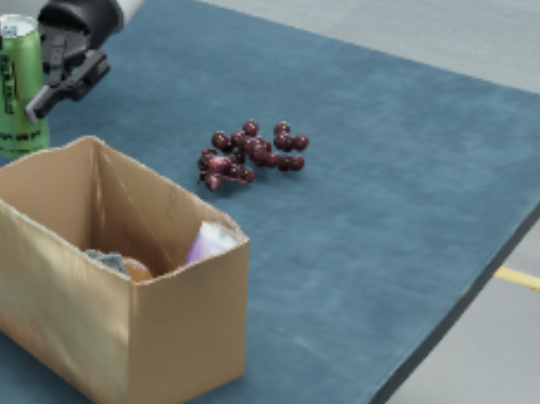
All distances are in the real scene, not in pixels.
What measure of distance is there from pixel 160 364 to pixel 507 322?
1.51m

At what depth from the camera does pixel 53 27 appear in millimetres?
1458

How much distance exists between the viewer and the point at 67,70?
1435mm

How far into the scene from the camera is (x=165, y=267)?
1.27 meters

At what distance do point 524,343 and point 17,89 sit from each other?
1.40m

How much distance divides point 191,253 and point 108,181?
0.16 metres

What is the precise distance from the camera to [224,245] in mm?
1174

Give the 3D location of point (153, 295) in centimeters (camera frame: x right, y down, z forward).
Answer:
(-9.7, 7.8, 110.5)

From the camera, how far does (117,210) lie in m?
1.30

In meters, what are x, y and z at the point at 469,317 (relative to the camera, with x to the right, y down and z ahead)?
(0.389, 0.224, 2.575)

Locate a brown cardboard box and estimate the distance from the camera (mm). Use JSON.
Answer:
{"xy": [151, 355], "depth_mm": 1144}

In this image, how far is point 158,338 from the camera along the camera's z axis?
113.9 centimetres

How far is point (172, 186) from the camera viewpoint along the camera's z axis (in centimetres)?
123.2

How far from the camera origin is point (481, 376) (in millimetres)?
2420

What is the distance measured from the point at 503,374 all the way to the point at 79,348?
1391mm

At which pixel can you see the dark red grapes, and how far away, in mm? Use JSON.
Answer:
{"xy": [220, 141], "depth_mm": 1522}
